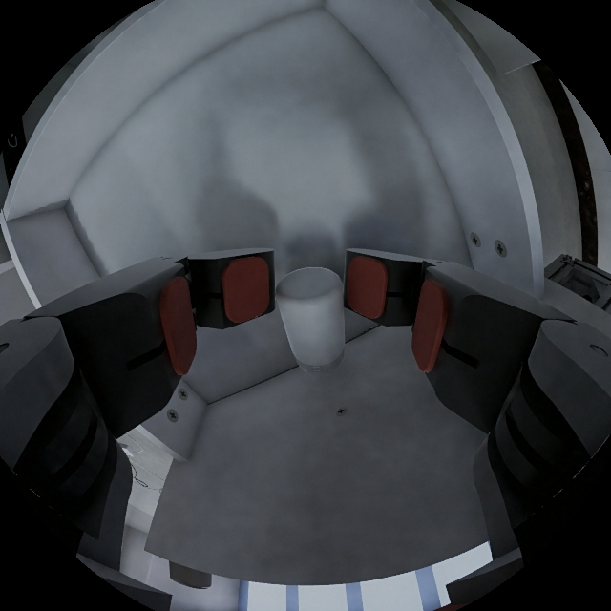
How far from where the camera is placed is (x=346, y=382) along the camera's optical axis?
0.167 meters

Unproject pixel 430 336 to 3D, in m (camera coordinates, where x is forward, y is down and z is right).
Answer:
(0.077, 0.011, 0.045)

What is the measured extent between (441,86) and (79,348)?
0.666 feet

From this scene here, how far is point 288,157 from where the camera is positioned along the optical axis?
14.4cm

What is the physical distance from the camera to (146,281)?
0.198ft

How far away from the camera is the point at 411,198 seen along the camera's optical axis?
157 mm

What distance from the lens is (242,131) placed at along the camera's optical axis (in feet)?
0.438

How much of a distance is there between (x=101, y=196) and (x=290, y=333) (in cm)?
21.4

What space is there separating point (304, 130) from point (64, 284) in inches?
9.35

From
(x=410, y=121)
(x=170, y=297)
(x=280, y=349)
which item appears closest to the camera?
(x=170, y=297)

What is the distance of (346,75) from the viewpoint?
0.114m

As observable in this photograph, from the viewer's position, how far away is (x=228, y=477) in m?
0.136

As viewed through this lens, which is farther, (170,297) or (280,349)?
(280,349)

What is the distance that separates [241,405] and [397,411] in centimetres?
15.1

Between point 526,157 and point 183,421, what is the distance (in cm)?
98.0

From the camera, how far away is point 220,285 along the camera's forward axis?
0.111m

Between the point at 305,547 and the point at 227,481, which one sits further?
the point at 227,481

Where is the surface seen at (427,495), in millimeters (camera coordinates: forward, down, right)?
(72, 86, 55)

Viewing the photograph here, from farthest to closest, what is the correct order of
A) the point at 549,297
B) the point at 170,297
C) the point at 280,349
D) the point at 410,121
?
the point at 280,349
the point at 410,121
the point at 549,297
the point at 170,297

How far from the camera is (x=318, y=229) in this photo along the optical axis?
0.167m

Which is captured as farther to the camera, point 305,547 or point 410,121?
point 410,121

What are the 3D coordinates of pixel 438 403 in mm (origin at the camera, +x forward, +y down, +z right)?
(110, 55, 75)

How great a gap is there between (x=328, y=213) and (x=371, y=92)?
108 millimetres
